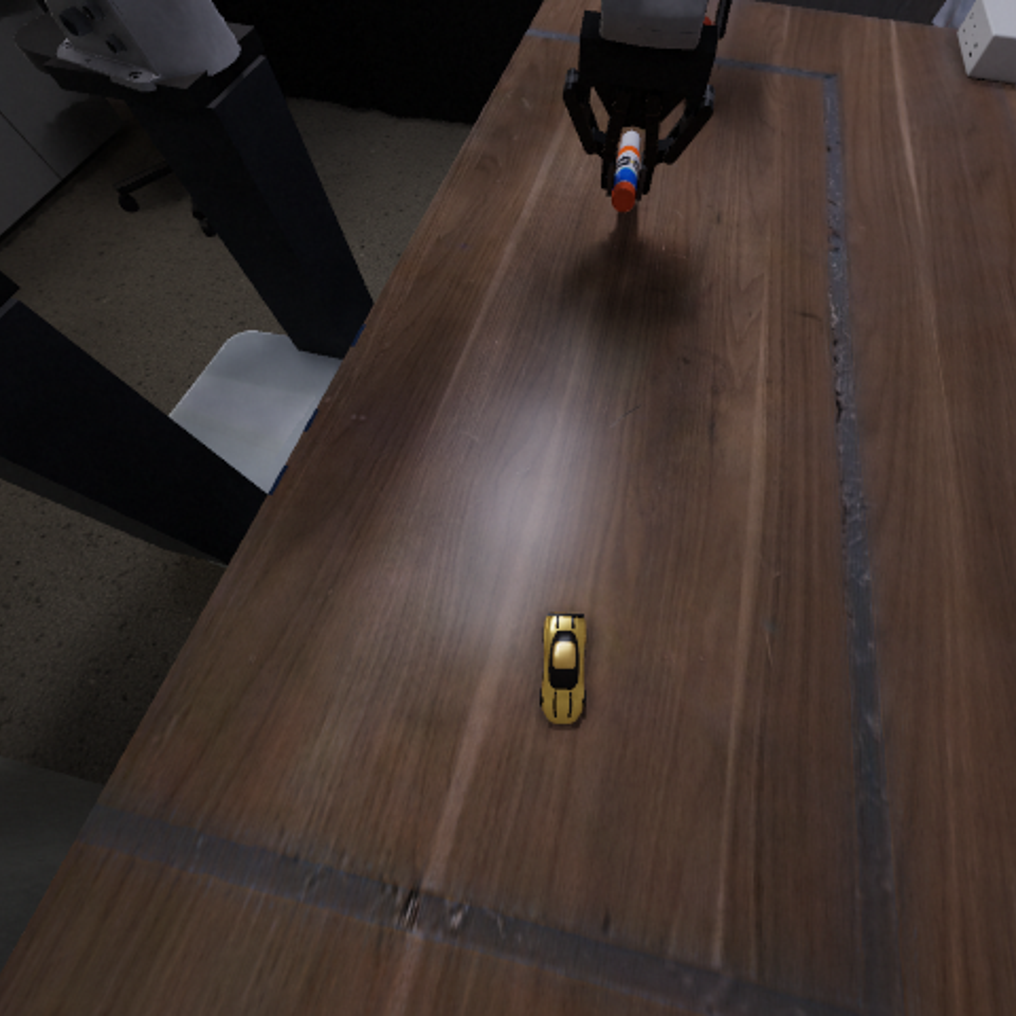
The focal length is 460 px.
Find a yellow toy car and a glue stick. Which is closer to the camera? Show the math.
Yellow toy car: at (570, 682), depth: about 31.2 cm
Glue stick: at (623, 180), depth: about 46.5 cm
Compare the depths: 31.2 < 46.5
Closer to the camera: yellow toy car
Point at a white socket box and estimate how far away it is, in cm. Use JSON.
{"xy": [987, 45], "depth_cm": 65.1}
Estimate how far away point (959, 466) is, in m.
0.41
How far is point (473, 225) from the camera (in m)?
0.52
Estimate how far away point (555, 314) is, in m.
0.47
